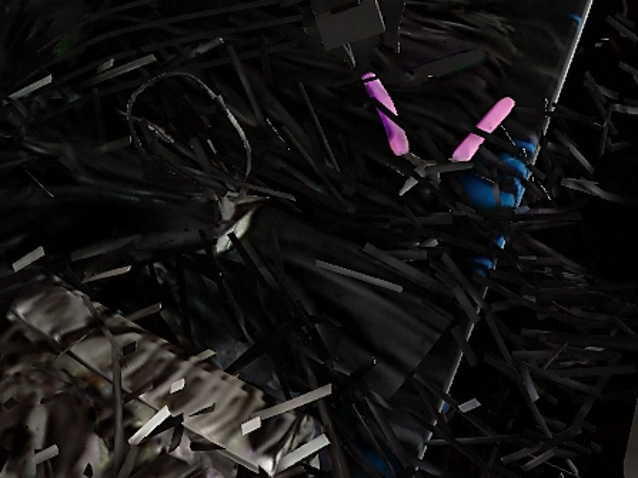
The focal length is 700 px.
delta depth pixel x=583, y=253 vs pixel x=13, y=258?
~445 millimeters
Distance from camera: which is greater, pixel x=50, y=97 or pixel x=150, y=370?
pixel x=50, y=97
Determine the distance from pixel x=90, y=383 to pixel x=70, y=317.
~58 millimeters
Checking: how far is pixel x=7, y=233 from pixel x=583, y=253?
~843 millimeters
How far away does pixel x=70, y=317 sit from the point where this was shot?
~566 millimeters
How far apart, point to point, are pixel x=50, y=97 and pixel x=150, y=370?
~364 millimeters
